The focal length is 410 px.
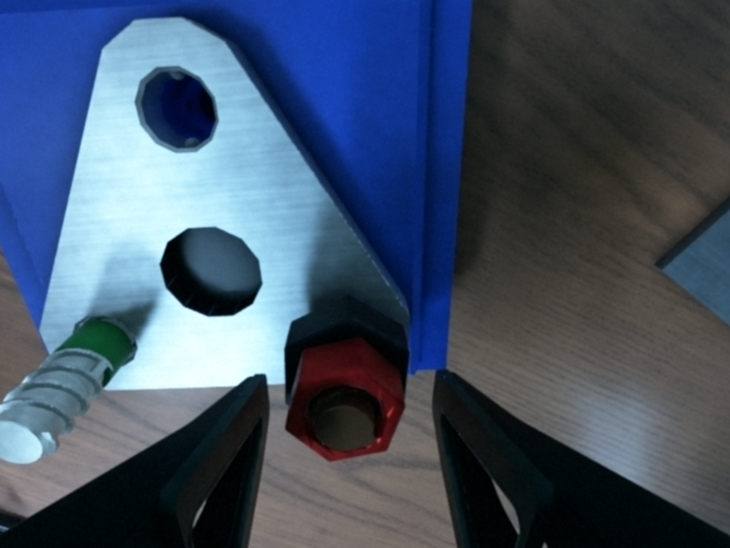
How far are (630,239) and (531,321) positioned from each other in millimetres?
64

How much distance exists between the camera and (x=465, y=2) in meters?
0.126

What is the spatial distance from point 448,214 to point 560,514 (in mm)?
109

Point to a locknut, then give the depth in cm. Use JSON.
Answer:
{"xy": [339, 361], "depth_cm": 11.0}

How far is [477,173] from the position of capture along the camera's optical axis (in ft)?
0.658

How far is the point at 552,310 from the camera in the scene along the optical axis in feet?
0.774

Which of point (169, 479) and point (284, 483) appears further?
point (284, 483)

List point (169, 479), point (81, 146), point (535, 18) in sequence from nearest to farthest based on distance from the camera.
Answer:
point (169, 479), point (81, 146), point (535, 18)

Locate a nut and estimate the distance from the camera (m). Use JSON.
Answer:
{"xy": [346, 312], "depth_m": 0.122}

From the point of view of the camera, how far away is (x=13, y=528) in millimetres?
53

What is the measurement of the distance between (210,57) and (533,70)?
0.139 metres

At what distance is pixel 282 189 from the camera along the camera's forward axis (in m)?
0.127

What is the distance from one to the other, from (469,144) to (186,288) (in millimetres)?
140

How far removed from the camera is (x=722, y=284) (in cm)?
22.4

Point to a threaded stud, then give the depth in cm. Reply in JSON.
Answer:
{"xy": [26, 410], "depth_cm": 10.8}

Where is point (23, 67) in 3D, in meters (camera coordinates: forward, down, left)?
(0.121, -0.063, 0.105)

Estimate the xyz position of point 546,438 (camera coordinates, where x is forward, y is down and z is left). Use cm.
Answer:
(8.0, 3.2, -3.5)

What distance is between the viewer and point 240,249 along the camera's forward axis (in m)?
0.146

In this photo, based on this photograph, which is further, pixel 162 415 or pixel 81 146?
pixel 162 415

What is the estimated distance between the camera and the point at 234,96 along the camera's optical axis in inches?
4.52
